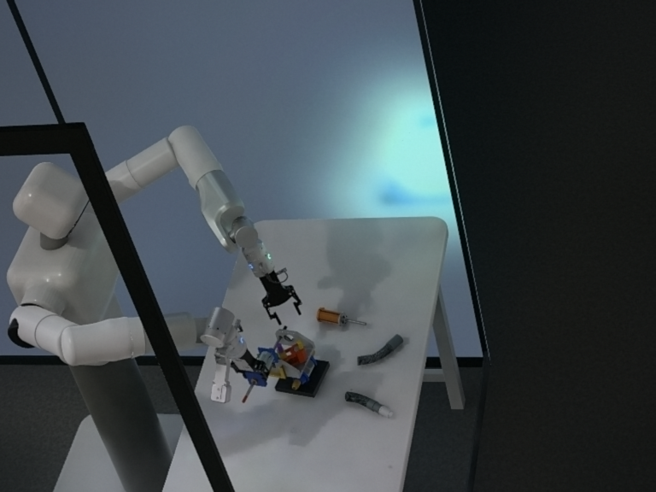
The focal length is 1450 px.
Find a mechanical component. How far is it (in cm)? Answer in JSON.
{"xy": [301, 374], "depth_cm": 366.6}
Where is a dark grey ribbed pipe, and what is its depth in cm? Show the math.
Location: (365, 360)
Endpoints: (357, 364), (403, 338)
Span in the image = √((403 − 357)² + (364 − 338)²) = 53 px
Real span ≈ 13.8 cm
Distance = focal length × real span ÷ span in the image = 1450 × 13.8 ÷ 53 = 377.5 cm
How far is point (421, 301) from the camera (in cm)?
386.9
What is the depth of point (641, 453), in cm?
427.1
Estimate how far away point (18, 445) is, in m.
4.811
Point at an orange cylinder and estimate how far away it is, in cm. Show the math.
Location: (323, 312)
Endpoints: (316, 313), (366, 323)
Span in the image = √((366 − 316)² + (323 − 313)²) = 51 px
Real span ≈ 13.9 cm
Distance = focal length × real span ÷ span in the image = 1450 × 13.9 ÷ 51 = 395.2 cm
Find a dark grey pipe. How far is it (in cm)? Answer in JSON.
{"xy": [366, 402], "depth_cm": 361.9}
